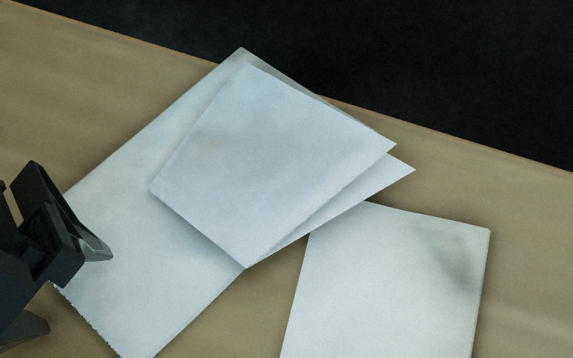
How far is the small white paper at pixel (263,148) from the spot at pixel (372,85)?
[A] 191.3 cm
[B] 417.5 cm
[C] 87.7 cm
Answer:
[C]
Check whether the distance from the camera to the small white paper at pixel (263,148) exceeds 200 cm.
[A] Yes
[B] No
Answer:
[B]
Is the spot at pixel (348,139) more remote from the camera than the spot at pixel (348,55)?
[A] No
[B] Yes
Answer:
[A]
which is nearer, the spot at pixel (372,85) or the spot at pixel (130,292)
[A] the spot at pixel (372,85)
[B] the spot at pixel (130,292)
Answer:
[B]
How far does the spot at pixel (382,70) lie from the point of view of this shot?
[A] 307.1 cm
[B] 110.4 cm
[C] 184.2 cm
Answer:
[C]
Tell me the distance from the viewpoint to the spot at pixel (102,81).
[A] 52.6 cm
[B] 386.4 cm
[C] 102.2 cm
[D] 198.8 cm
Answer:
[C]
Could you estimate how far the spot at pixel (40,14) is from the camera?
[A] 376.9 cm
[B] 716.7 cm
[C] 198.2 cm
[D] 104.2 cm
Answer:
[D]
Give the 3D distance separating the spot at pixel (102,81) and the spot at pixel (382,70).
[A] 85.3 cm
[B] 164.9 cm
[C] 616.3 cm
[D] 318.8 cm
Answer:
[A]
